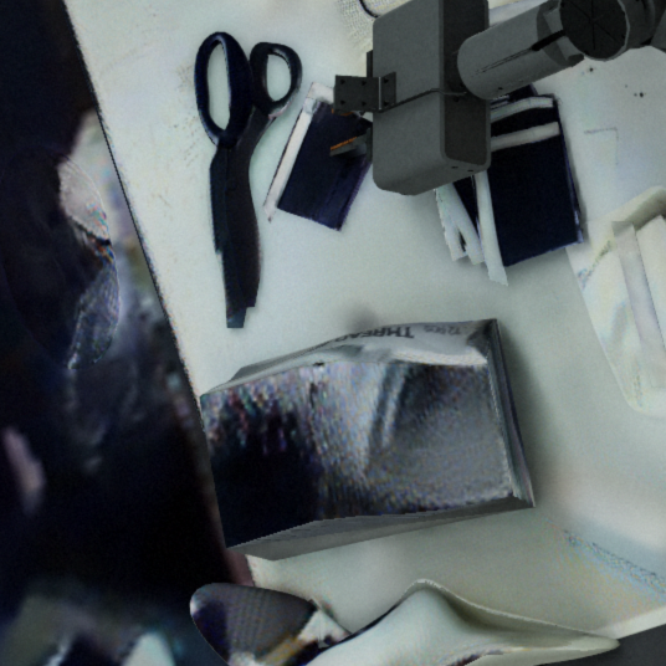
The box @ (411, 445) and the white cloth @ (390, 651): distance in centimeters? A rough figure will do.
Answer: 18
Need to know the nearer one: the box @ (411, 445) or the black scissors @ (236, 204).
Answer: box
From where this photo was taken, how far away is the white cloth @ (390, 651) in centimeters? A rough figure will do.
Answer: 120
